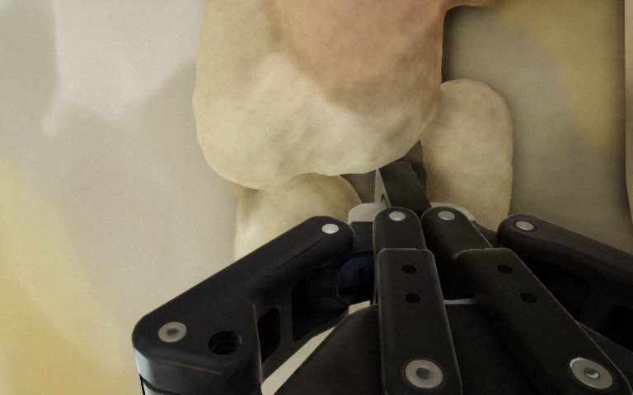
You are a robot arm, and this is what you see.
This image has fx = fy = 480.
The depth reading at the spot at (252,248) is 7 inches.
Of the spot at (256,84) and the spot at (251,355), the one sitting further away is the spot at (256,84).
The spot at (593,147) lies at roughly 6 inches from the camera.
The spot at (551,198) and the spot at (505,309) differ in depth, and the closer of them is the spot at (505,309).
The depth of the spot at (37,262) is 10 inches.
